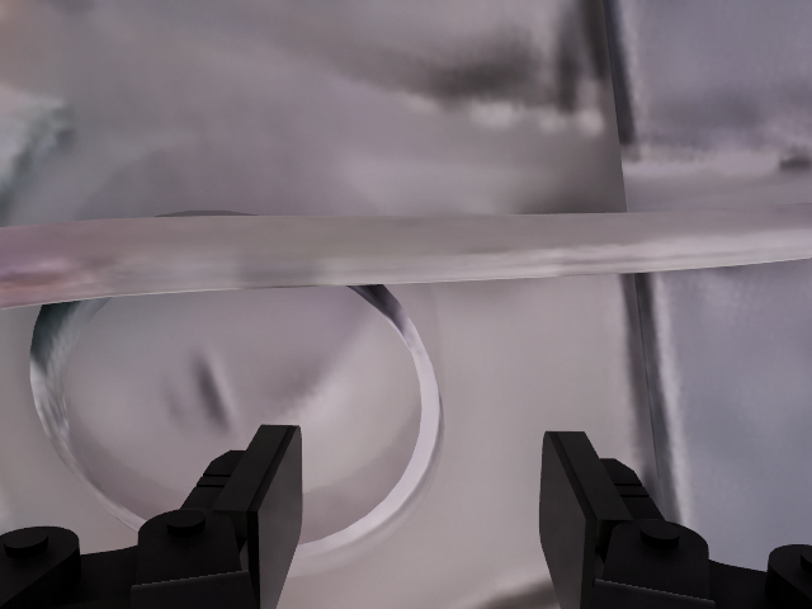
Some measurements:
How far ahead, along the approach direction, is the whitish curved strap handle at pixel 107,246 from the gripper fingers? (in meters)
0.007 meters
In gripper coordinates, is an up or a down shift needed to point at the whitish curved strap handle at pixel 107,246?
up
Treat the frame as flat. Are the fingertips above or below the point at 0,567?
above
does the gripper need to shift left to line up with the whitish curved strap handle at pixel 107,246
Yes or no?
yes
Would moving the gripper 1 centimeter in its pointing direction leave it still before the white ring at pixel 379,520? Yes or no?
yes
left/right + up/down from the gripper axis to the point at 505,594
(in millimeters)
20 millimeters to the right, 44 millimeters down
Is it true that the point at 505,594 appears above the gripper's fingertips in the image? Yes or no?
no
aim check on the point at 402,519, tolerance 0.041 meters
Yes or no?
yes
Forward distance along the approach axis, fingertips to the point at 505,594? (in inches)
1.5 inches
